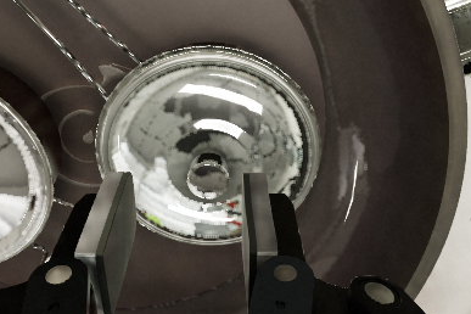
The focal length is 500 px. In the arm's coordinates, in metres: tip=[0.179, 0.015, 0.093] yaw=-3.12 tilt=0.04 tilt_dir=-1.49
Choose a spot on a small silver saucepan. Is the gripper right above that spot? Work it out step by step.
Small silver saucepan: pixel (209, 48)
Spot straight below the gripper: (198, 118)
Gap right in the picture ≈ 0.005 m
Gap up in the picture ≈ 0.026 m
Picture right, in the arm's axes = (cos(yaw), sin(yaw)) = (cos(-3.12), sin(-3.12)) = (-1.000, -0.022)
Picture up, in the arm's axes = (-sin(yaw), cos(yaw)) = (0.022, -1.000)
Move = gap right × picture right + gap up × picture up = 0.005 × (-1.000, -0.022) + 0.026 × (0.022, -1.000) = (-0.004, -0.026) m
Target = tip + move = (0.179, 0.015) + (-0.004, -0.026) = (0.175, -0.011) m
Length of the move = √((-0.004)² + (-0.026)²) = 0.026 m
Lined up (within 0.02 m)? 0.026 ≥ 0.02, so no
